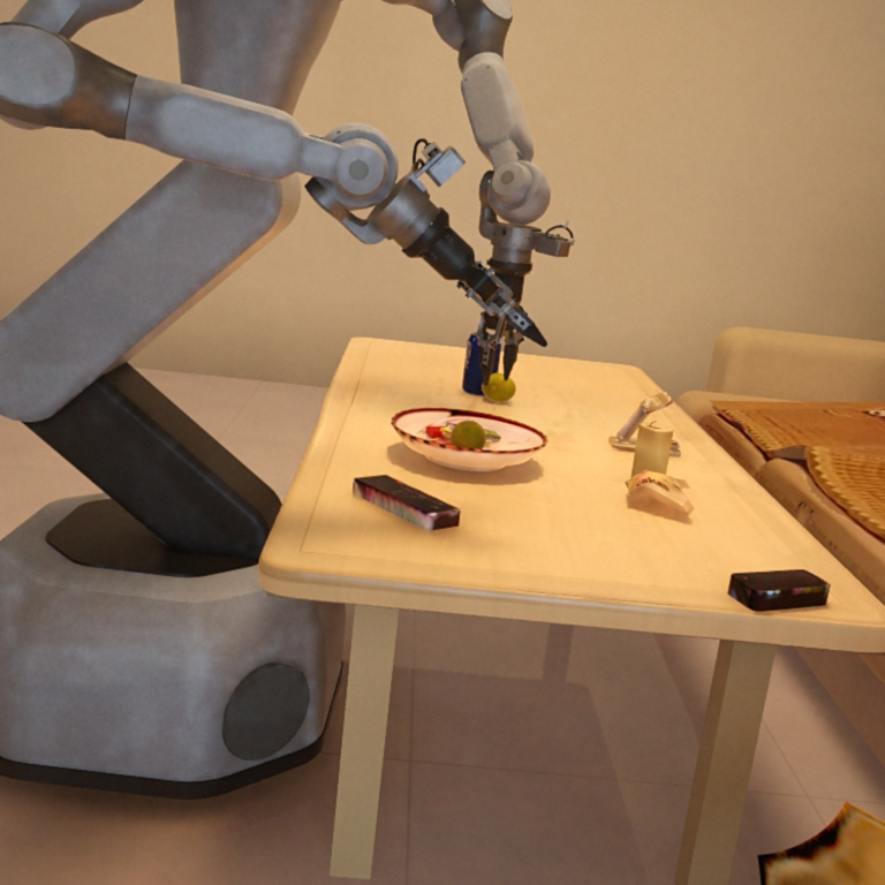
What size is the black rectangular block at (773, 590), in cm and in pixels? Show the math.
Real size ≈ 11.1 cm
Opposite edges: (727, 593), (830, 587)
Size in the image = √((830 − 727)² + (593 − 587)²) = 103 px
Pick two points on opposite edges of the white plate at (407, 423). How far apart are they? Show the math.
Real size ≈ 20.5 cm
Opposite edges: (396, 431), (541, 449)
Size in the image = √((541 − 396)² + (449 − 431)²) = 146 px
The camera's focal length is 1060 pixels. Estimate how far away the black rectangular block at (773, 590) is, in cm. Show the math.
Distance from the camera = focal length × real size ÷ size in the image = 1060 × 11.1 ÷ 103 = 114.2 cm
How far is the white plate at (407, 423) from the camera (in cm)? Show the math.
Distance from the camera = focal length × real size ÷ size in the image = 1060 × 20.5 ÷ 146 = 148.8 cm
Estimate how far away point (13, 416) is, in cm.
145.7
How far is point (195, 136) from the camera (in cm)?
111.5
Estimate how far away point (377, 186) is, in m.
1.164
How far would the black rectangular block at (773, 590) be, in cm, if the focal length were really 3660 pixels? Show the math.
Distance from the camera = focal length × real size ÷ size in the image = 3660 × 11.1 ÷ 103 = 394.4 cm
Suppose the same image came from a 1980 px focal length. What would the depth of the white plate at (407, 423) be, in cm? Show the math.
Distance from the camera = focal length × real size ÷ size in the image = 1980 × 20.5 ÷ 146 = 278.0 cm
